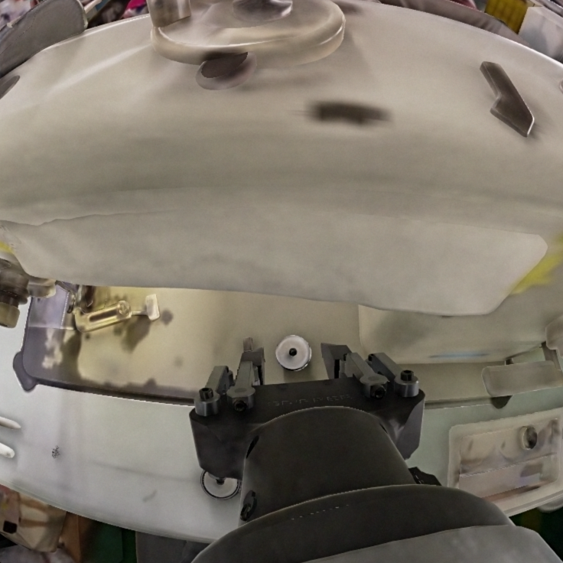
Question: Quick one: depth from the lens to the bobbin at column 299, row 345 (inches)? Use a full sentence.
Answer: In camera coordinates, the bobbin at column 299, row 345 has a depth of 9.3 in.

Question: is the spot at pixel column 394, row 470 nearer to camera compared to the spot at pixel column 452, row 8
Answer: yes

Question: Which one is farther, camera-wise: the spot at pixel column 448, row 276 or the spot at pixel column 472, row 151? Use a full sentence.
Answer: Between the spot at pixel column 448, row 276 and the spot at pixel column 472, row 151, the greater distance from the camera belongs to the spot at pixel column 448, row 276.

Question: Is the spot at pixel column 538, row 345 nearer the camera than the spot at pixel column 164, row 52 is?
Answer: no

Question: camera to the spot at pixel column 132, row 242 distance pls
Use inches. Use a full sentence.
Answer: The distance between the camera and the spot at pixel column 132, row 242 comes out to 3.4 in.

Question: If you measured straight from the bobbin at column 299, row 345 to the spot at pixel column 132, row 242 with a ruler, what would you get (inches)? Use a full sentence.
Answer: The actual distance between the bobbin at column 299, row 345 and the spot at pixel column 132, row 242 is close to 6.7 in.

